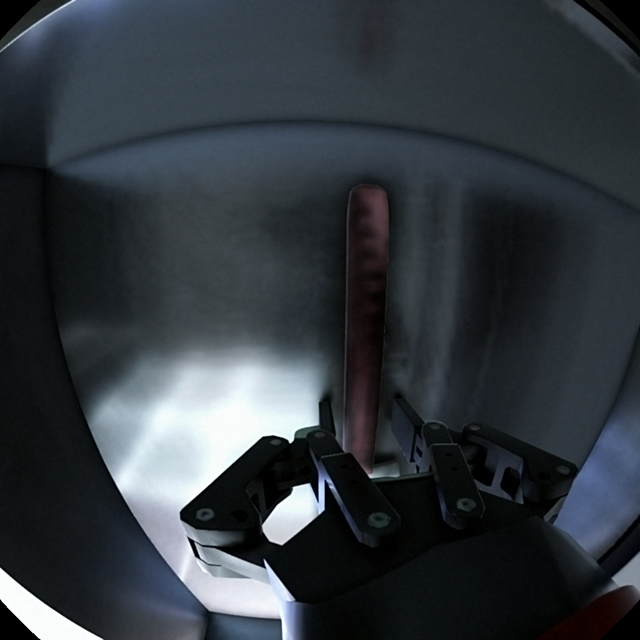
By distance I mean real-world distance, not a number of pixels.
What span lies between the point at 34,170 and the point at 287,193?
164 millimetres

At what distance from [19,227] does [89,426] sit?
5.91 inches

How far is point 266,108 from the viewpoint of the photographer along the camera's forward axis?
102 millimetres

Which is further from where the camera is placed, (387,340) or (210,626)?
(210,626)

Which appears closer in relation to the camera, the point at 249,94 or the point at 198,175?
the point at 249,94

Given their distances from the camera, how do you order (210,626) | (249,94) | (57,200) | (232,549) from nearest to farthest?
(232,549) → (249,94) → (57,200) → (210,626)

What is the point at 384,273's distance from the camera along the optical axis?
132mm

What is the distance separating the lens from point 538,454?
0.275 feet

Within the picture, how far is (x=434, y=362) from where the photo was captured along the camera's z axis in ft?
0.519

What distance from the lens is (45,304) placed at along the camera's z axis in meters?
0.128

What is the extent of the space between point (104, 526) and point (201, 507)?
7.88 inches

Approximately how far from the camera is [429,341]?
15.4 cm

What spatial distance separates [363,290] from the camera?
0.437ft

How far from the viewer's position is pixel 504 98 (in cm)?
6.8

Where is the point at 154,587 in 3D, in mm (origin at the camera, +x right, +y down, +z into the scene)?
(-179, 288, 184)

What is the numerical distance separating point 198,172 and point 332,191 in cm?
6.7

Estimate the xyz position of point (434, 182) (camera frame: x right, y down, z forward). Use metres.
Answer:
(0.058, -0.069, 0.129)
